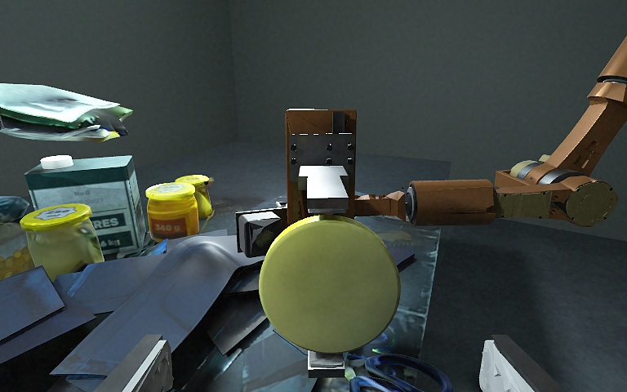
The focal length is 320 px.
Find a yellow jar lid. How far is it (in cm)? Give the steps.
Position in the image: (339, 287)
Edges: (259, 284), (400, 284)
Size in the image = 400 - 259 = 141 px
Physical size: about 5.8 cm
Distance = focal length * physical size / size in the image = 320 * 5.8 / 141 = 13.2 cm
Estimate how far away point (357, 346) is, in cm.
13.5
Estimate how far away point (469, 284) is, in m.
1.694
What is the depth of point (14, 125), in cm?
35.3
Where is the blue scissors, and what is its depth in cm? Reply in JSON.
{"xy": [386, 380], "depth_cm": 31.1}
